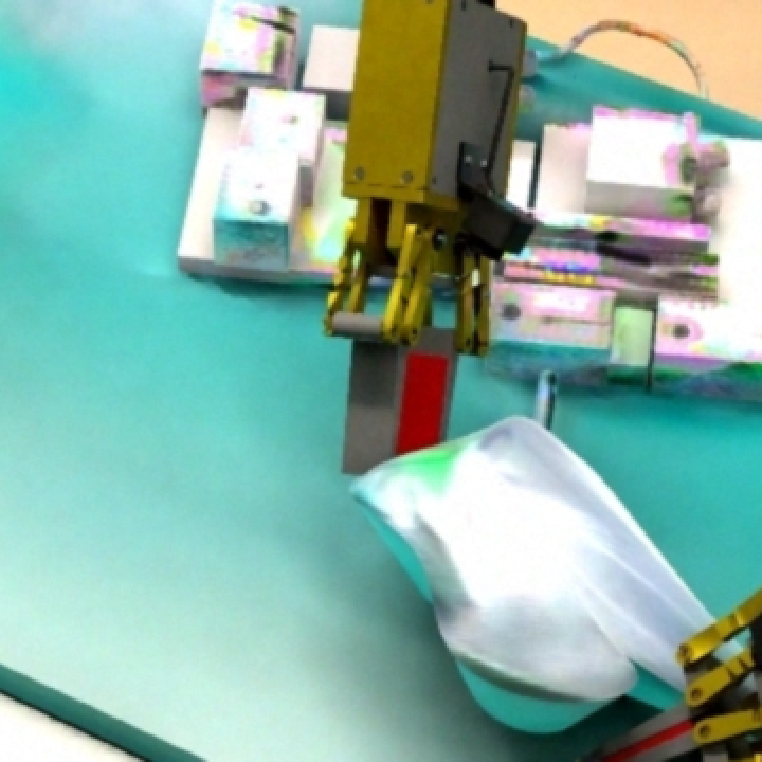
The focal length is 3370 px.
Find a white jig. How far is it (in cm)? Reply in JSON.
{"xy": [591, 282], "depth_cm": 160.6}
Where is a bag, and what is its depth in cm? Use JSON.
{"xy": [595, 633], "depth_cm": 138.5}
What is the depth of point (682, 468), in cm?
157.5
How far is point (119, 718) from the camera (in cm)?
149.7
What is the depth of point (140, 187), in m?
1.677
